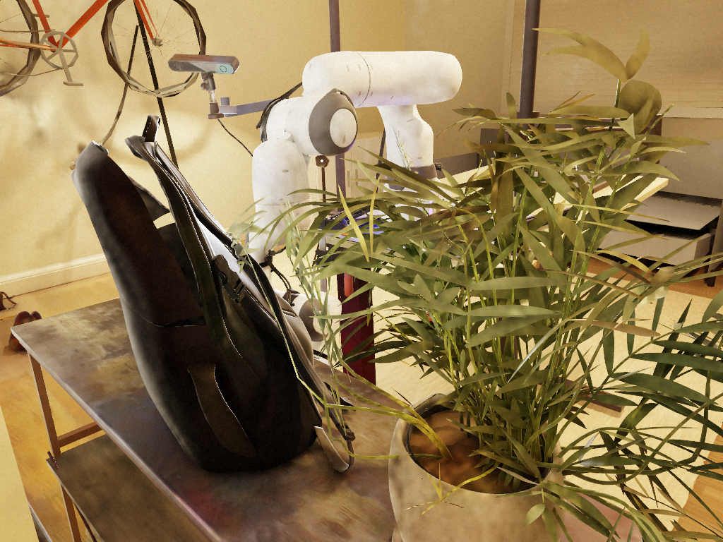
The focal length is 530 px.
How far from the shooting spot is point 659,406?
2123 millimetres

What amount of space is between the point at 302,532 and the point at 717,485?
170.2cm

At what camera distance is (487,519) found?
423mm

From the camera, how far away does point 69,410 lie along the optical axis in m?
2.20

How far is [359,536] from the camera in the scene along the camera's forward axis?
1.942ft

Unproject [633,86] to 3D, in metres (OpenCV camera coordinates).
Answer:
(0.154, -0.105, 0.302)

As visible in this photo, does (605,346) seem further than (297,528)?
No

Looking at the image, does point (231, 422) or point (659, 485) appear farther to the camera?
point (231, 422)

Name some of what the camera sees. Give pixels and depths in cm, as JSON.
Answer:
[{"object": "black backpack", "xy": [248, 414], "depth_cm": 66.6}, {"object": "green potted palm plant", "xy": [482, 444], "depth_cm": 48.5}]

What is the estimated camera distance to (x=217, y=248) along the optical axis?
2.499 ft

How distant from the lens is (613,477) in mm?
1748

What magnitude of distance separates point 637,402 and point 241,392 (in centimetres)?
199.1

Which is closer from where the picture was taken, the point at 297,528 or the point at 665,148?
the point at 665,148

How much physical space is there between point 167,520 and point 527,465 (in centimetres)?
86.4

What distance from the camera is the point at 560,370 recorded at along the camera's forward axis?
0.42 metres

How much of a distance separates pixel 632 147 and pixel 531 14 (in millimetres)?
816

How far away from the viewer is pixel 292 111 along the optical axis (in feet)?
3.24

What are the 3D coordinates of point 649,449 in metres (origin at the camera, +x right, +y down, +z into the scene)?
(0.213, 0.132, 0.394)
